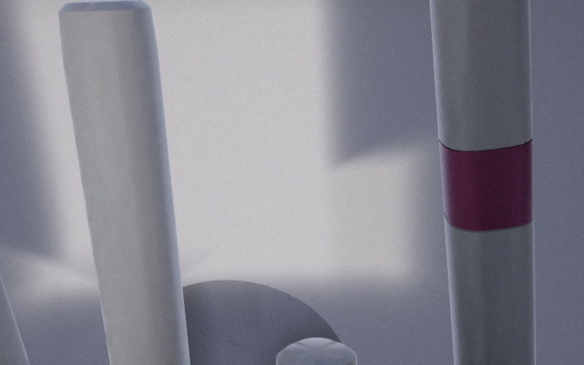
- The white marker @ 138,331: less than 20 centimetres from camera? Yes or no?
- yes
- How much distance separates the camera from the surface at 474,187? Report lengths in cm. Roughly is fine. Write numbers in words.
- eight centimetres
- what depth is the surface at 126,192 at
Report lengths in cm. Roughly is fine. Write numbers in words.
- eight centimetres
- Estimate the distance from the camera to the surface at 504,218. Report lengths in cm. Roughly is fine. Write numbers in words.
- eight centimetres
